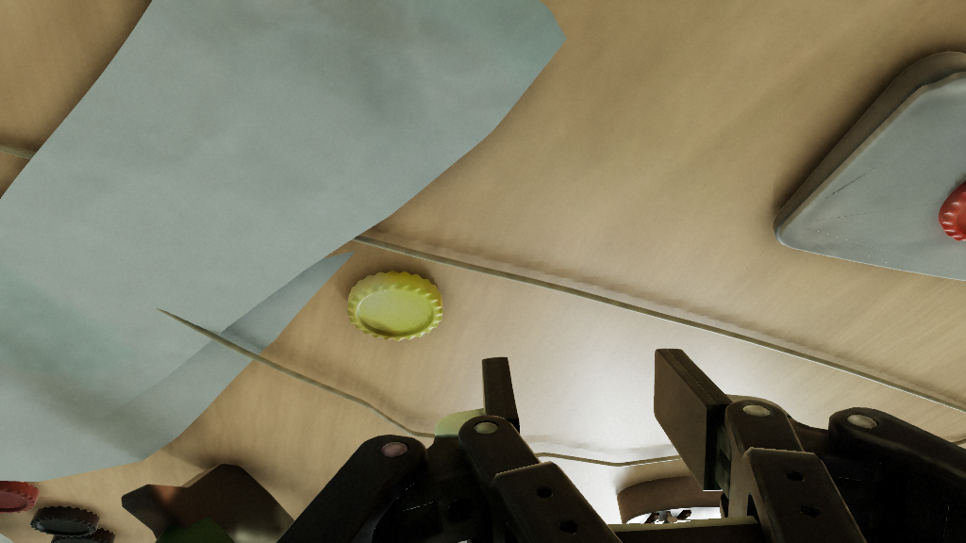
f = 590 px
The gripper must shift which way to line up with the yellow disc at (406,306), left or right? Horizontally, the yellow disc at (406,306) is offset from the gripper to the left.
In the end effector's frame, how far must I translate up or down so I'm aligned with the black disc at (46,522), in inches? The gripper's vertical error to the black disc at (46,522), expressed in its own frame, is 5.6 in down.
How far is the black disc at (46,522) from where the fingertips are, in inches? The black disc at (46,522) lies roughly 12.9 in from the fingertips.
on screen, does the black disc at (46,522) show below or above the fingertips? The black disc at (46,522) appears below the fingertips in the camera image.
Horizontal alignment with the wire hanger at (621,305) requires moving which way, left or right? Measured against the claw, the wire hanger at (621,305) lies right.
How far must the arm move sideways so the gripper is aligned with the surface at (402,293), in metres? The lateral offset of the surface at (402,293) from the gripper fingertips is 0.053 m left.
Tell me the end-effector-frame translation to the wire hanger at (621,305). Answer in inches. In the end effector's own frame, reaching the wire hanger at (621,305) takes a move of 0.9 in right, 0.4 in up and 1.6 in forward.
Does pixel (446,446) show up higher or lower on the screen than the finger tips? Pixel (446,446) is lower in the picture.
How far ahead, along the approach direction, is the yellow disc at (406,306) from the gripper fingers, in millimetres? The forward distance from the fingertips along the approach axis to the yellow disc at (406,306) is 34 mm.
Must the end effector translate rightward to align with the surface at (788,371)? Yes.
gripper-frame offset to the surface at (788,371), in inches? The TCP reaches the surface at (788,371) after a tool-frame translation of 4.2 in right, 1.3 in down and 3.0 in forward.
